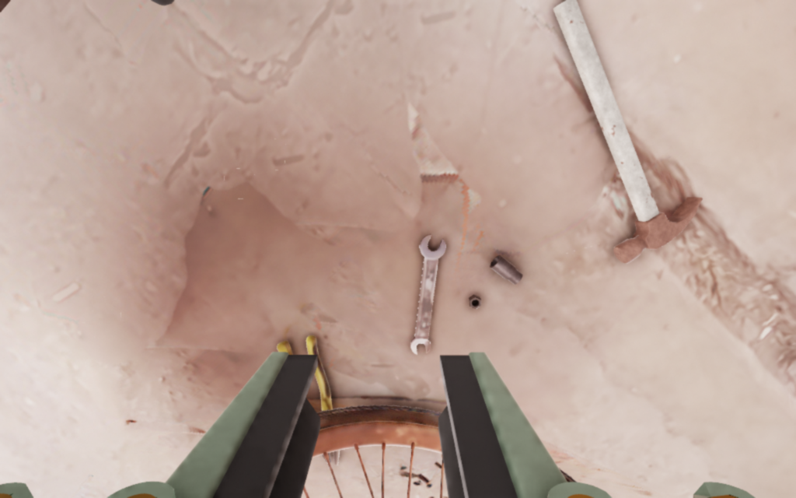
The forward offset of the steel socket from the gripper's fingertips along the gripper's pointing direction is 41.7 cm.
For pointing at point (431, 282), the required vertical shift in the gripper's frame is down.
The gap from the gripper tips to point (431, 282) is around 44.7 cm.
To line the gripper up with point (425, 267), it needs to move 4.0 cm right.
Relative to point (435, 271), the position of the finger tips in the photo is lower.
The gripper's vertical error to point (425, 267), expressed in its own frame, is 8.4 cm down.
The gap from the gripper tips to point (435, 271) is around 44.4 cm.
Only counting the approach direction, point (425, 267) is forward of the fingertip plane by 43.2 cm.
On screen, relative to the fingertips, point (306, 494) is lower.
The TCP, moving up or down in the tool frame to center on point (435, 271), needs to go 9.1 cm down.
